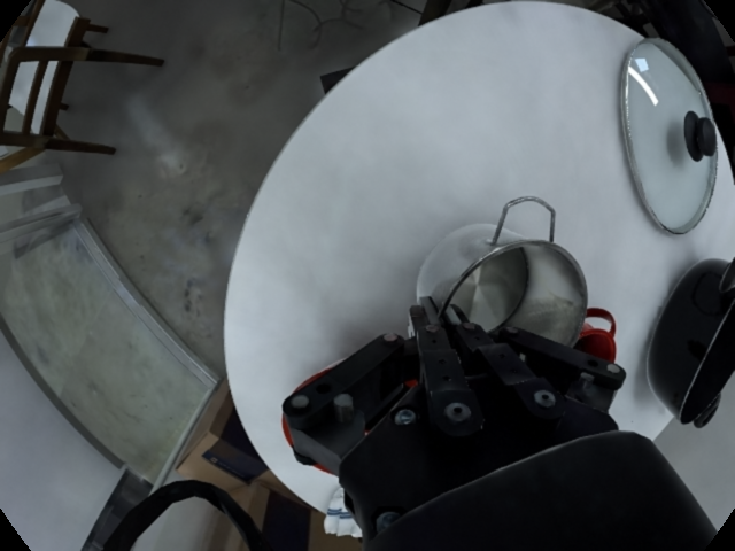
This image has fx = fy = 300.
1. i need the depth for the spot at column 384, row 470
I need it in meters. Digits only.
0.061
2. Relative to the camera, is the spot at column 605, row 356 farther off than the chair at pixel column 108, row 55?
no
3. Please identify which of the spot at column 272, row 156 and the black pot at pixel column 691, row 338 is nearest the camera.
black pot at pixel column 691, row 338
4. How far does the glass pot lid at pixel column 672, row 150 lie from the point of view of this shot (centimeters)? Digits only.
17.8
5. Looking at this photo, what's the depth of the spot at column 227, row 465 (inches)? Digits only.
24.4
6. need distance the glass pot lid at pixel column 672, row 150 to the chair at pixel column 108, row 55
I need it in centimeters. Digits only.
128.2
